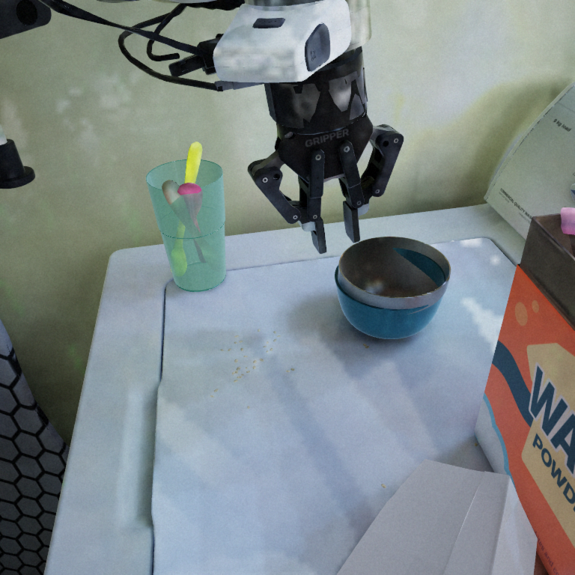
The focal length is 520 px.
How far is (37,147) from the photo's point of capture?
0.691m

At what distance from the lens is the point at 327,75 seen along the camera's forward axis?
373 millimetres

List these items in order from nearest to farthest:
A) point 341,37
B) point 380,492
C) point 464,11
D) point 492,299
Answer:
point 341,37
point 380,492
point 492,299
point 464,11

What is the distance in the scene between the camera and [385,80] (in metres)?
0.711

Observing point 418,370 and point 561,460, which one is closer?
point 561,460

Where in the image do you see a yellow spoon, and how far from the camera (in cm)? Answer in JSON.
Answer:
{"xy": [192, 159], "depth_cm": 60.7}

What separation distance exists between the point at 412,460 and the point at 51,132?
0.592 m

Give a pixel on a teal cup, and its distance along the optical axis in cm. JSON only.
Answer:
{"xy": [187, 216], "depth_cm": 57.2}

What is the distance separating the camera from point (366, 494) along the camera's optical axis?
0.414 metres

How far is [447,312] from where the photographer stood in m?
0.589

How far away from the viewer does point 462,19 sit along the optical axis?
68.0cm

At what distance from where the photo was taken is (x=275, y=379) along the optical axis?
1.700ft

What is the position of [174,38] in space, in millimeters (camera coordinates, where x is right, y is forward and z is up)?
(-139, 640, 304)

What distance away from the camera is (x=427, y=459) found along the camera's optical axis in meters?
0.437

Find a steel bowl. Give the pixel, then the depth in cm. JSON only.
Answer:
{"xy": [397, 284], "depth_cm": 61.1}

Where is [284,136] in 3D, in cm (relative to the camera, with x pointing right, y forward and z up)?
(-0.2, 42.0, 12.1)

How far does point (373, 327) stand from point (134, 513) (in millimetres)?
279

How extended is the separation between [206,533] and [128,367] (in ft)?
0.689

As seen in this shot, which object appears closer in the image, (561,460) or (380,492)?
(561,460)

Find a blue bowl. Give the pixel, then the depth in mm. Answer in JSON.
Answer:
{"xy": [380, 317], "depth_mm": 520}

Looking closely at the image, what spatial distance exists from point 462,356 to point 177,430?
0.951 ft
